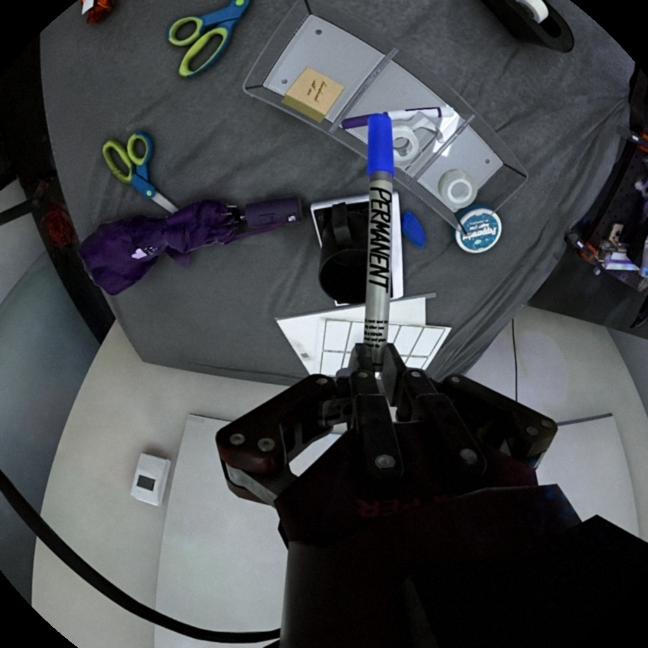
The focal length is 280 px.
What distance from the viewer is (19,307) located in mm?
927

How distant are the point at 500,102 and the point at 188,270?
562 mm

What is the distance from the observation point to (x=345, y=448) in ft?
0.27

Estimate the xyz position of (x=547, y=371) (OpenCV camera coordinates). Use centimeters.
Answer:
(98.2, 20.7, 94.9)

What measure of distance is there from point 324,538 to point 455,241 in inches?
17.59

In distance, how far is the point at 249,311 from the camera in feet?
1.78

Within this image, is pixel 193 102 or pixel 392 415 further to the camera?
pixel 392 415

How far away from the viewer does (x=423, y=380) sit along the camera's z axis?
0.388ft

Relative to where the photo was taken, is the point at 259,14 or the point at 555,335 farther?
the point at 555,335

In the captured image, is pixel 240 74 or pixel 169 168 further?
pixel 169 168

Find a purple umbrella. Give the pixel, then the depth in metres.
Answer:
[123,249], 0.352 metres

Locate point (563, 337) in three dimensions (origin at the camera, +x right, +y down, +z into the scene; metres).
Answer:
(1.295, 0.074, 1.126)

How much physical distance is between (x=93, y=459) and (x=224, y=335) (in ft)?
1.71

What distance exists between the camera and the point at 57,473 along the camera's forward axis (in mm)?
437

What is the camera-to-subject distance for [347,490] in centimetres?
6.5

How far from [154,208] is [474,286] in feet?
1.89

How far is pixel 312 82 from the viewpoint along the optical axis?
223mm

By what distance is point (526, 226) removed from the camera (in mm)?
360

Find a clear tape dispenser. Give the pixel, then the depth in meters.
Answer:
[400, 128], 0.259 meters
